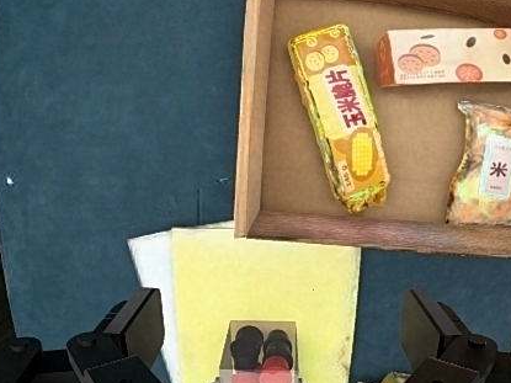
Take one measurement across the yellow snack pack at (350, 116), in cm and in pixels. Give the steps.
Real size ≈ 6.1 cm
Edges: (314, 128), (373, 110)
Size in pixels = √((373 − 314)² + (128 − 110)²) = 62 px
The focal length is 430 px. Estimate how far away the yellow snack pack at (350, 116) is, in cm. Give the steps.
Depth = focal length × real size ÷ size in pixels = 430 × 6.1 ÷ 62 = 42.3 cm
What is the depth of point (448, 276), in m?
0.498
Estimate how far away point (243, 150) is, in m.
0.351
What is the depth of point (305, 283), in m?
0.492
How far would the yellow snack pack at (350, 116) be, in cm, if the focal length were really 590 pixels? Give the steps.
Depth = focal length × real size ÷ size in pixels = 590 × 6.1 ÷ 62 = 58.0 cm
